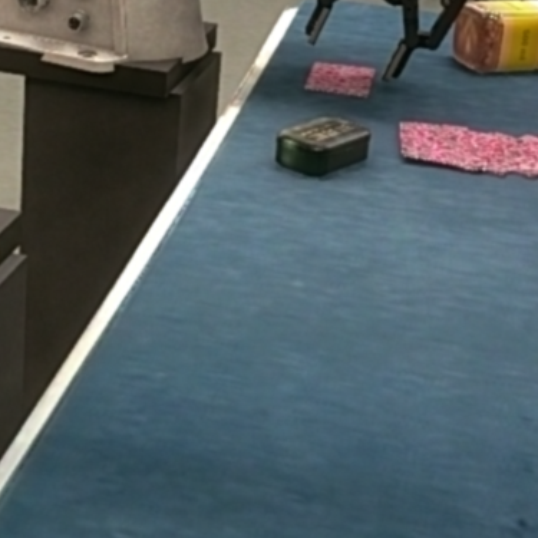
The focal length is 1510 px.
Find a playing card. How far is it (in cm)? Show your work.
Location: (446, 137)
Edges: (400, 138), (470, 145)
Size in the image = sqrt((470 - 400)^2 + (145 - 138)^2) = 70 px
Real size ≈ 5.6 cm
Depth = focal length * real size / size in the image = 1510 * 5.6 / 70 = 120.8 cm
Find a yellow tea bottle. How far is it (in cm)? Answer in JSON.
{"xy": [488, 35], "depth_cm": 140.8}
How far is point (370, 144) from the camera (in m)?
1.21
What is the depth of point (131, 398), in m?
0.80
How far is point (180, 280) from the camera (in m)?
0.94
